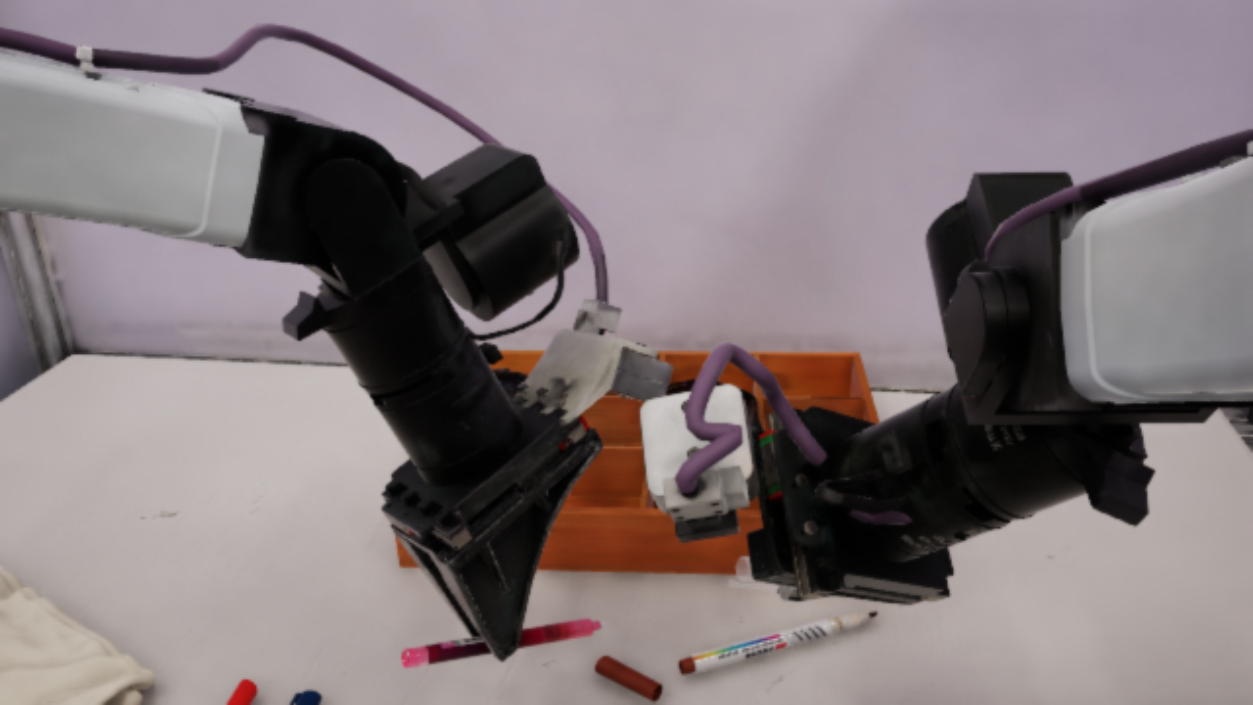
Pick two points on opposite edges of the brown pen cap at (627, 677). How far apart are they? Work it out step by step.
Real size ≈ 4.3 cm
Edge pixels: (597, 662), (661, 694)
Size in pixels = √((661 − 597)² + (694 − 662)²) = 72 px
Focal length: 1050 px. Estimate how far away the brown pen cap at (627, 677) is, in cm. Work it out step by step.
Distance from the camera = focal length × real size / size in pixels = 1050 × 4.3 / 72 = 62.7 cm
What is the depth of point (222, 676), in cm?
64.3
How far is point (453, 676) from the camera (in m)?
0.64
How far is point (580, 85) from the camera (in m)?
0.93
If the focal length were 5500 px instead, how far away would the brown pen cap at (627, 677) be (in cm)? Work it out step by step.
Distance from the camera = focal length × real size / size in pixels = 5500 × 4.3 / 72 = 328.5 cm
